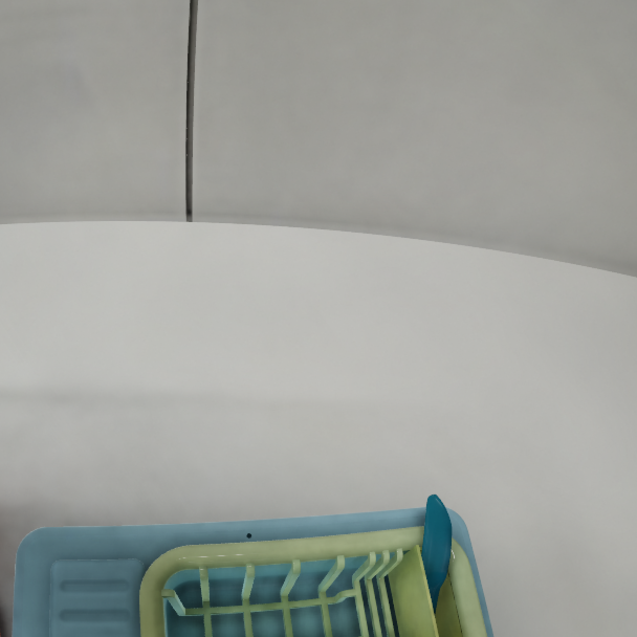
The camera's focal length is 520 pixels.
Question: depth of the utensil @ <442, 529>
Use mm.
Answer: 262

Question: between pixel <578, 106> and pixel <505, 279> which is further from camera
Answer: pixel <505, 279>

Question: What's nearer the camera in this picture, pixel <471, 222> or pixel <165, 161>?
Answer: pixel <165, 161>

